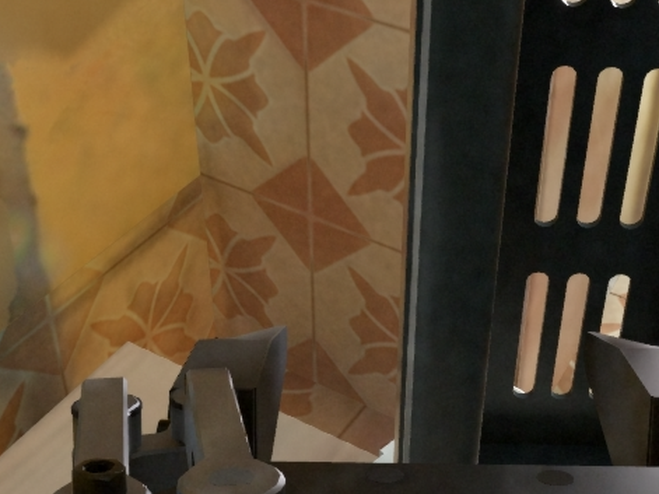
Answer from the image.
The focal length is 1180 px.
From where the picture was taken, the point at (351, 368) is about 5.4 feet away.
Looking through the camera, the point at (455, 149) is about 0.6 feet away.
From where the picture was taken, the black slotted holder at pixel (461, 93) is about 0.6 feet away.
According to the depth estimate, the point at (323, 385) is 5.6 feet from the camera.
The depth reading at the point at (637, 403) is 0.6 feet.
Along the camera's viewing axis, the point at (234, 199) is 5.2 feet out.
